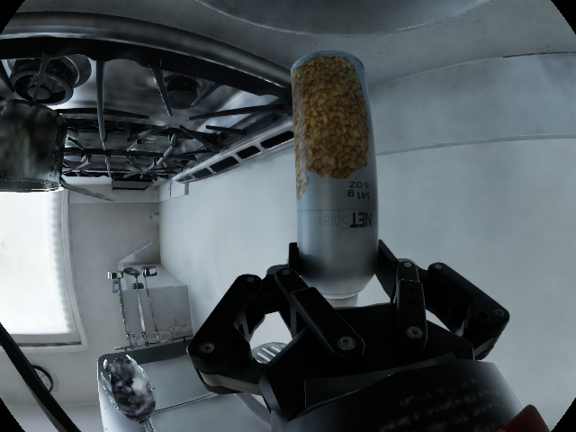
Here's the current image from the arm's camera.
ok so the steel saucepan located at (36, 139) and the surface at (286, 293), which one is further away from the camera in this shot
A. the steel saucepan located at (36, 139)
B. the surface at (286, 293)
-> A.
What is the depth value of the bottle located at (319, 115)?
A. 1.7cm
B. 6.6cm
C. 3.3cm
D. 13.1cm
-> D.
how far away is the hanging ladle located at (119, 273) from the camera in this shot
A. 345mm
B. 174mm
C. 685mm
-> C.
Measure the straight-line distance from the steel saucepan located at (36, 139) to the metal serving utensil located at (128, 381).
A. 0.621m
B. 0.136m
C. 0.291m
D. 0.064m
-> C.
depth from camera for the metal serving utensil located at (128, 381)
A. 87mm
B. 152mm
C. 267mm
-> B.
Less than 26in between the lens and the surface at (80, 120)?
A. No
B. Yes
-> B.
